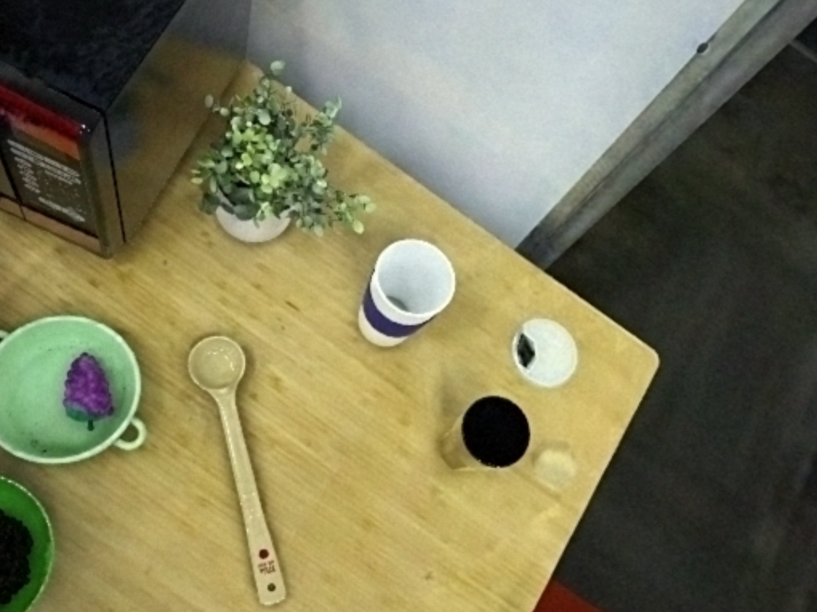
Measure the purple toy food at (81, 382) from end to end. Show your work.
Actual span ≈ 7.1 cm
Edge pixels: (74, 360), (94, 420)
Span in pixels = √((94 - 74)² + (420 - 360)²) = 63 px
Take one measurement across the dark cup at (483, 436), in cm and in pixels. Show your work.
Actual span ≈ 7.7 cm
Edge pixels: (462, 415), (511, 464)
Span in pixels = √((511 - 462)² + (464 - 415)²) = 69 px
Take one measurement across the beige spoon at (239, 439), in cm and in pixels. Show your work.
Actual span ≈ 28.1 cm
Edge pixels: (208, 338), (283, 579)
Span in pixels = √((283 - 208)² + (579 - 338)²) = 252 px
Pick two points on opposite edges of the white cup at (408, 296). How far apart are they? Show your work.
Actual span ≈ 8.6 cm
Edge pixels: (370, 277), (438, 311)
Span in pixels = √((438 - 370)² + (311 - 277)²) = 76 px
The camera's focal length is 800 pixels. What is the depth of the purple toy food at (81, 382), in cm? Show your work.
Distance = focal length · actual span / span in pixels = 800 · 7.1 / 63 = 90.2 cm
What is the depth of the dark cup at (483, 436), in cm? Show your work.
Distance = focal length · actual span / span in pixels = 800 · 7.7 / 69 = 89.3 cm
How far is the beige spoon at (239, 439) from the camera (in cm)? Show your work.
Distance = focal length · actual span / span in pixels = 800 · 28.1 / 252 = 89.2 cm
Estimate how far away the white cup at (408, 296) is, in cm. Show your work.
Distance = focal length · actual span / span in pixels = 800 · 8.6 / 76 = 90.5 cm
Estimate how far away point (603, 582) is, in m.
1.803
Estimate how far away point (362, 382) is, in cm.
96.4
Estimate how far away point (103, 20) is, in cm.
71.3
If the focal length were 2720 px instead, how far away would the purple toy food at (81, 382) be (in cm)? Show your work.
Distance = focal length · actual span / span in pixels = 2720 · 7.1 / 63 = 306.5 cm
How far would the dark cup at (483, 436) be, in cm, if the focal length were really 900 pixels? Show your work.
Distance = focal length · actual span / span in pixels = 900 · 7.7 / 69 = 100.4 cm
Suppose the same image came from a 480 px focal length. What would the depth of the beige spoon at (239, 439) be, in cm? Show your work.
Distance = focal length · actual span / span in pixels = 480 · 28.1 / 252 = 53.5 cm
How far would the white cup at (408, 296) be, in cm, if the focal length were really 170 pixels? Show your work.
Distance = focal length · actual span / span in pixels = 170 · 8.6 / 76 = 19.2 cm
